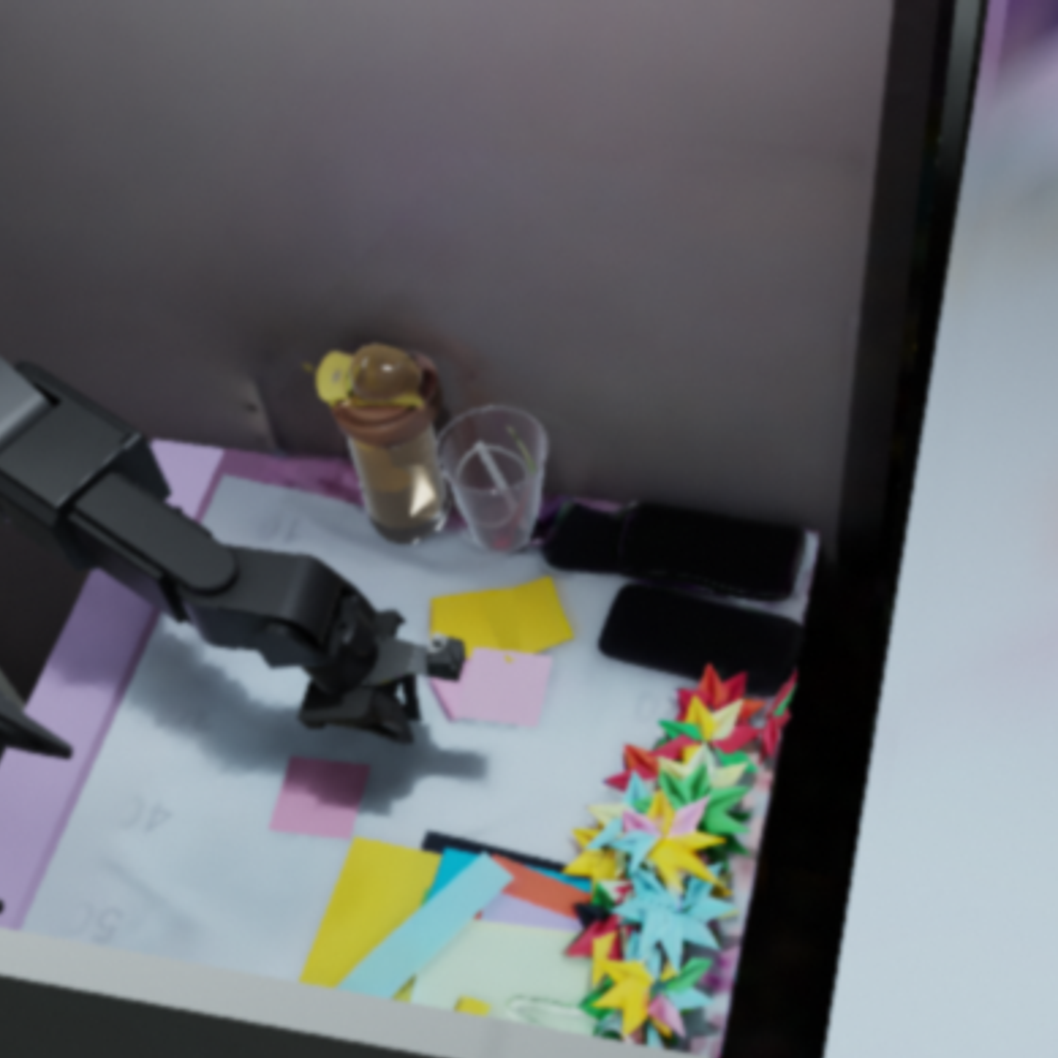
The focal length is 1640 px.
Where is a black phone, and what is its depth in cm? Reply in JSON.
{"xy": [694, 643], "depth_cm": 146.1}
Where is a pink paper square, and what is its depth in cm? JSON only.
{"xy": [523, 686], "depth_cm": 145.0}
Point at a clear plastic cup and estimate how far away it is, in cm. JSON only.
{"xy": [512, 515], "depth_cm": 147.0}
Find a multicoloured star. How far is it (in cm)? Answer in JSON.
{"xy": [730, 738], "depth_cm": 139.1}
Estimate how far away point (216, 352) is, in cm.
149.6
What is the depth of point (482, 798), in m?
1.40
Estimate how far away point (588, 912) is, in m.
1.32
